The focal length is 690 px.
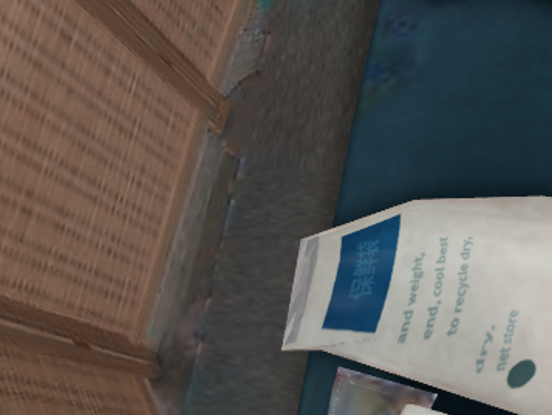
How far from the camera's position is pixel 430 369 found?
0.282 metres

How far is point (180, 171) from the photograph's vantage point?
4.144ft

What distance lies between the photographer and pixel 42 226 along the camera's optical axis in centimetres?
99.3

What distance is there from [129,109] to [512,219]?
3.019 ft

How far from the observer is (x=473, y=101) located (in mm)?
336

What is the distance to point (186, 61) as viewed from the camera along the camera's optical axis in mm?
1238

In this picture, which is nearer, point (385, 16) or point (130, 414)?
point (385, 16)

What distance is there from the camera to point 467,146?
329mm

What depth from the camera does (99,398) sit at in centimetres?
103.4

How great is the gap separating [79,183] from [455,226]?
842mm

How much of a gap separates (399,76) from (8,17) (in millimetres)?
709

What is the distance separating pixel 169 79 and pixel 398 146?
0.912 metres

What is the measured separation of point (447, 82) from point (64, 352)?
0.828 m

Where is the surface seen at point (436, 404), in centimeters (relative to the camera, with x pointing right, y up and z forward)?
(6.9, -8.5, 29.4)

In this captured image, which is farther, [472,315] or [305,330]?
[305,330]

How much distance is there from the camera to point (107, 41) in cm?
107.0

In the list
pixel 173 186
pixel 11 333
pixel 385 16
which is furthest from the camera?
pixel 173 186

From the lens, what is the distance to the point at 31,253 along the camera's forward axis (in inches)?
38.56

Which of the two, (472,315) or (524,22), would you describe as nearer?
(472,315)

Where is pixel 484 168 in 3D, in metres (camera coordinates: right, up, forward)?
(0.097, 0.018, 0.322)

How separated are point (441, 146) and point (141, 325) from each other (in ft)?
3.145

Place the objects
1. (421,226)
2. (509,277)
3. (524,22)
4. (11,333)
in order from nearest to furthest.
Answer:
(509,277)
(421,226)
(524,22)
(11,333)

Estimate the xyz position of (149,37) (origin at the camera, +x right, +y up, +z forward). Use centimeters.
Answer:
(-20.7, 27.6, 114.7)
